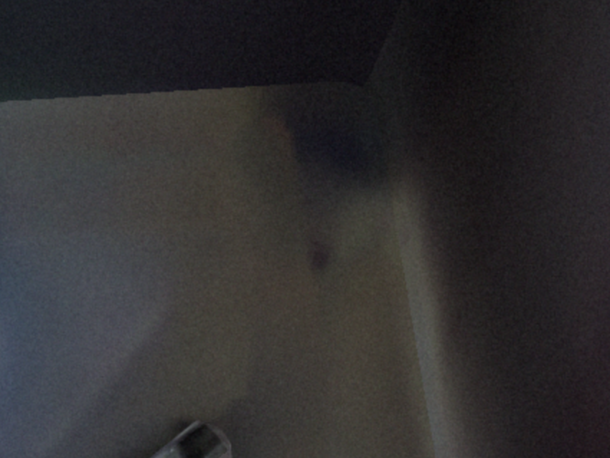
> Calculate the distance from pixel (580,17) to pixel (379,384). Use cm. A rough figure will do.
19 centimetres
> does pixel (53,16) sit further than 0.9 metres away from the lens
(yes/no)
no
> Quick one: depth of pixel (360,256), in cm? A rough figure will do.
64 centimetres
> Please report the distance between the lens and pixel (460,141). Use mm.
579 millimetres
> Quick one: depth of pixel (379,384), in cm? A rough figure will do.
62 centimetres
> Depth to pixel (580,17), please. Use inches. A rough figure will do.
19 inches
